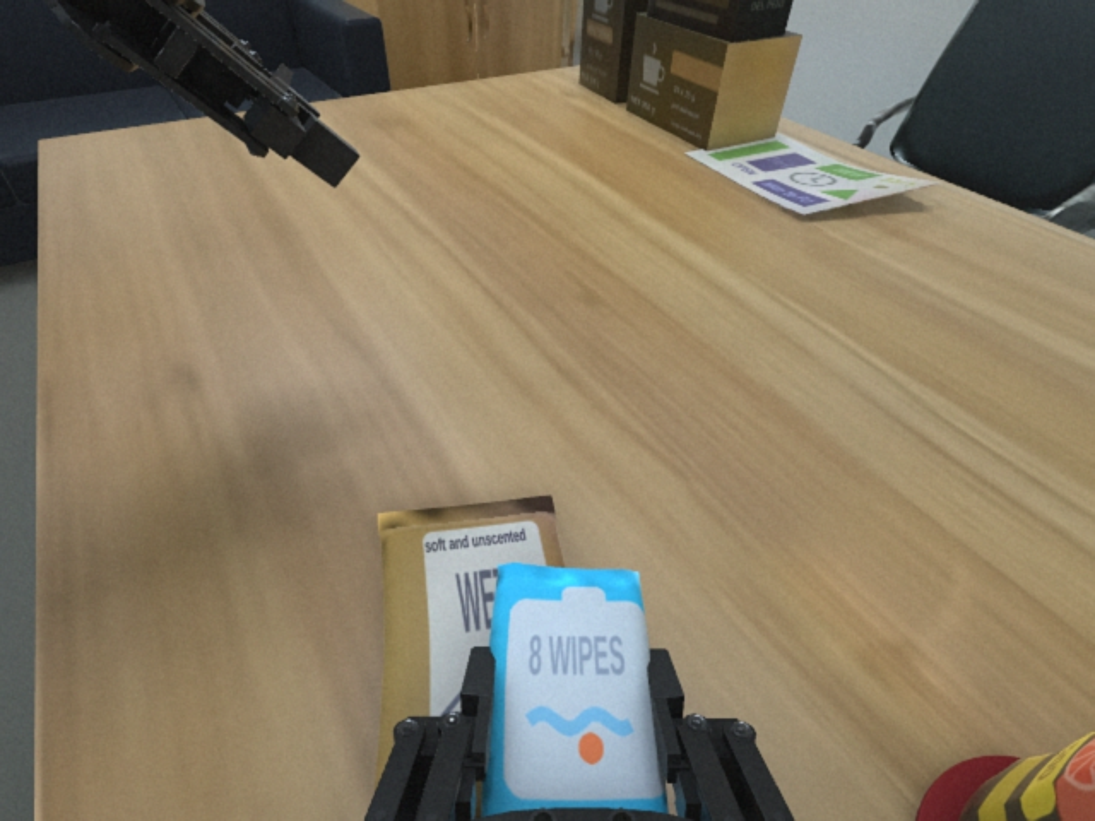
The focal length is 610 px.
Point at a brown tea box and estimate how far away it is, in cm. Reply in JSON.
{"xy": [707, 103], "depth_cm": 61.3}
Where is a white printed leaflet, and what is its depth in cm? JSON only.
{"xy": [815, 182], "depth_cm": 57.5}
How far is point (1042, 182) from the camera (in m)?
1.22
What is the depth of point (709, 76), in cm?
59.9
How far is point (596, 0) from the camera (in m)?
0.72
